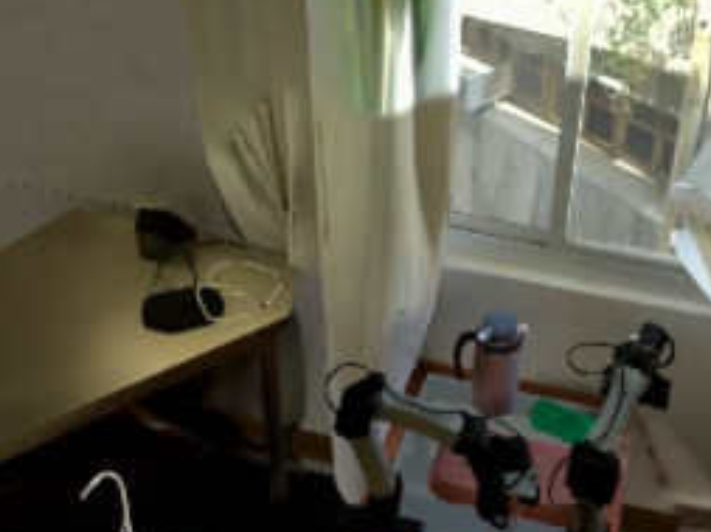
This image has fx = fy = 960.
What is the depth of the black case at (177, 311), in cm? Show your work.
Actual size ≈ 19.4 cm
Opposite edges: (140, 318), (224, 303)
Size in pixels = √((224 − 140)² + (318 − 303)²) = 85 px
Depth = focal length × actual size / size in pixels = 960 × 19.4 / 85 = 219.1 cm
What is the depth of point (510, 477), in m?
2.04
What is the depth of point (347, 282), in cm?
218.0
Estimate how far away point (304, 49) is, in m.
2.08
